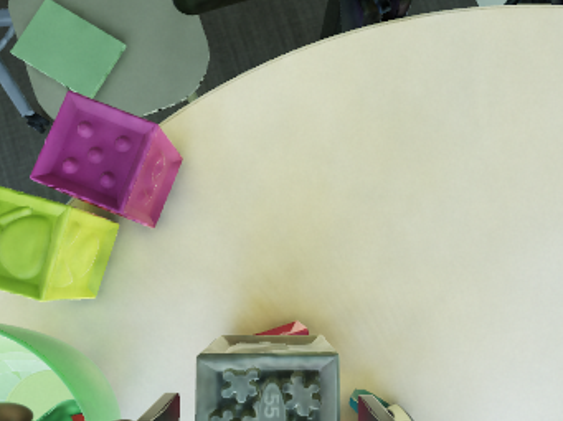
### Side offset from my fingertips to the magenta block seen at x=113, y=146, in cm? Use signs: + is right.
-8.9

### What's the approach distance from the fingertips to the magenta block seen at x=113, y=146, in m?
0.026

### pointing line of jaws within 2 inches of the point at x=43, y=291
nope

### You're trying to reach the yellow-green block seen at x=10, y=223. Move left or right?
left

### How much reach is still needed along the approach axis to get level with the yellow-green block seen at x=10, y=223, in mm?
24

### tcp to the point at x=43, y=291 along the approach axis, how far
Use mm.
22

